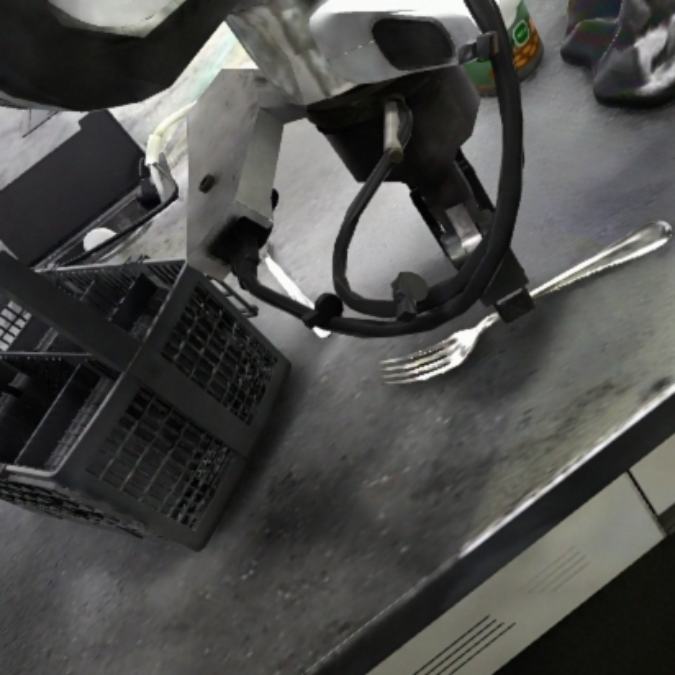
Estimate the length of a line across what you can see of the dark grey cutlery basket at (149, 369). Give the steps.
Actual span ≈ 17.5 cm
Edges: (94, 527), (106, 264)
Apparent span = sqrt((106 - 94)^2 + (527 - 264)^2) = 263 px
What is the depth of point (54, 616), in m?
0.479
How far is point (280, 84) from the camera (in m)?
0.303
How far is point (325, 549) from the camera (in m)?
0.414
